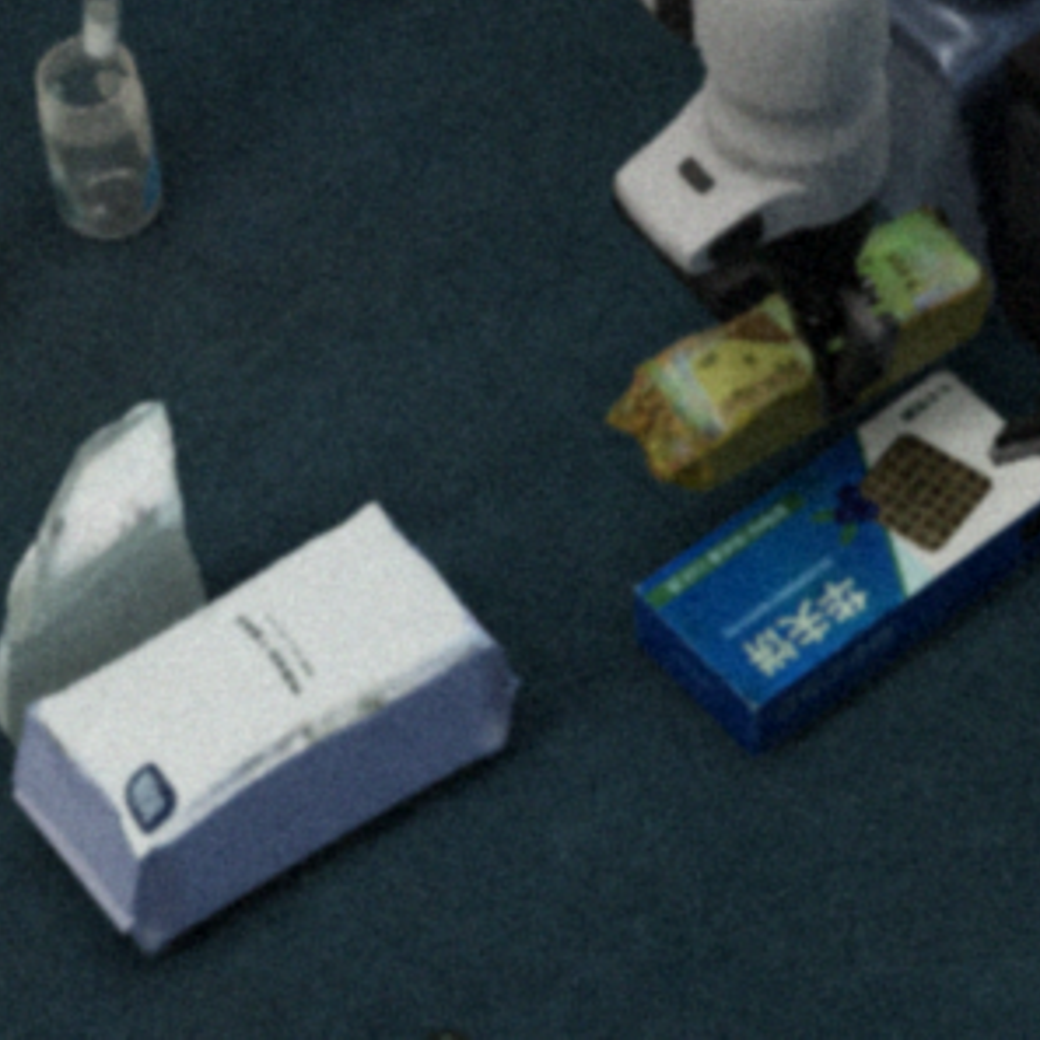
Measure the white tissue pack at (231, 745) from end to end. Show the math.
Actual size ≈ 23.3 cm
Endpoints: (56, 849), (465, 608)
Size in the image = √((465 − 56)² + (849 − 608)²) = 475 px
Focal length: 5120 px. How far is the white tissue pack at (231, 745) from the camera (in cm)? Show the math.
Depth = focal length × actual size ÷ size in the image = 5120 × 23.3 ÷ 475 = 251.1 cm
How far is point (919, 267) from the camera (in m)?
2.59
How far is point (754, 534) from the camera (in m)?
2.61
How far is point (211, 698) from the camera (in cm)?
248.6
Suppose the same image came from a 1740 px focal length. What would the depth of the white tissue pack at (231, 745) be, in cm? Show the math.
Depth = focal length × actual size ÷ size in the image = 1740 × 23.3 ÷ 475 = 85.4 cm
